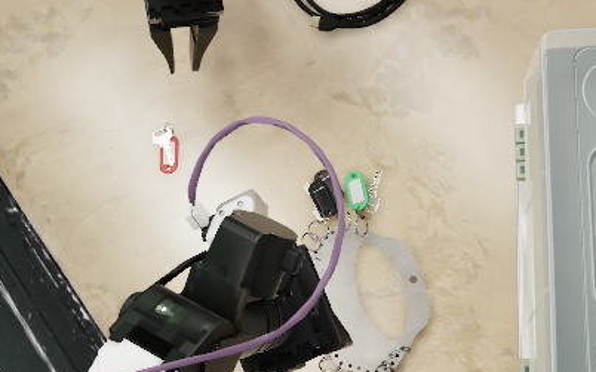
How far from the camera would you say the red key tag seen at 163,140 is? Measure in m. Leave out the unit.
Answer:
1.34
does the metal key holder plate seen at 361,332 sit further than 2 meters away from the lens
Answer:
no
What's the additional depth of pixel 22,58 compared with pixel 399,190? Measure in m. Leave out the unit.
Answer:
0.19
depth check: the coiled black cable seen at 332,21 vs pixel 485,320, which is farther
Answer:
coiled black cable seen at 332,21
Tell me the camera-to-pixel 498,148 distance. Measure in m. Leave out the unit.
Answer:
1.25
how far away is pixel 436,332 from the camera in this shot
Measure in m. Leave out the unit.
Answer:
1.18
